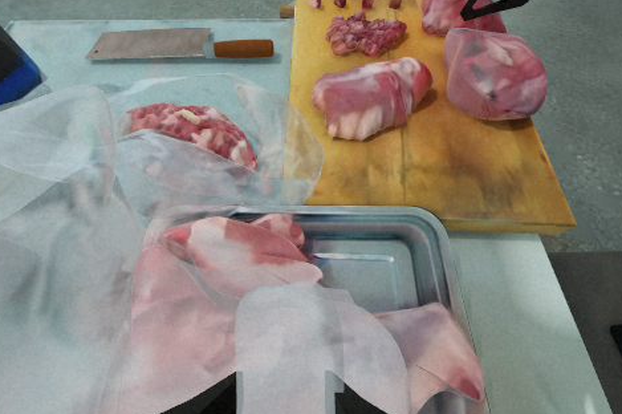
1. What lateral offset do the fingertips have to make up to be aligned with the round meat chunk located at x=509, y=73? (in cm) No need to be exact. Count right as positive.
+25
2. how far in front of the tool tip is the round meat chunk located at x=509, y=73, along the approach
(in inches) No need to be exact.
9
